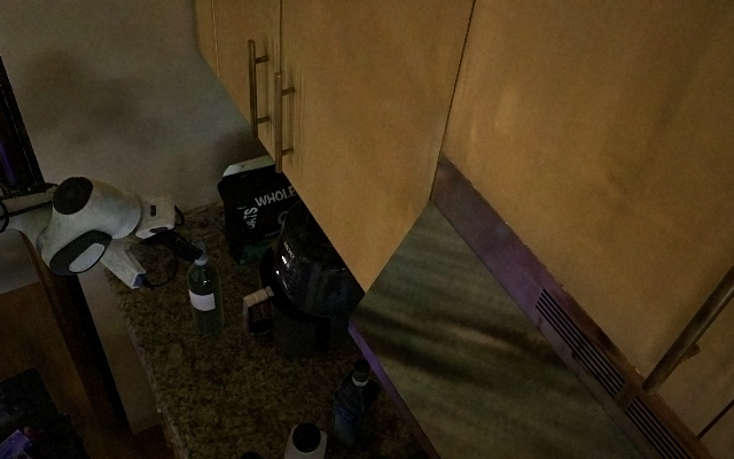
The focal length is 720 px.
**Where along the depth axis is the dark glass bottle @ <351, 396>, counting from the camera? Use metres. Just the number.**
1.43

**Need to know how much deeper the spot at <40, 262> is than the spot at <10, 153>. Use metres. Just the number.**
0.27

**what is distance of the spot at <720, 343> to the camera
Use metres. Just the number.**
0.54

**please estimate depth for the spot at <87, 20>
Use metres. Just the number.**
1.37

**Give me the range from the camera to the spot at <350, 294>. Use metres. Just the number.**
1.58

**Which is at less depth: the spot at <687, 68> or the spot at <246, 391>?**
spot at <687, 68>

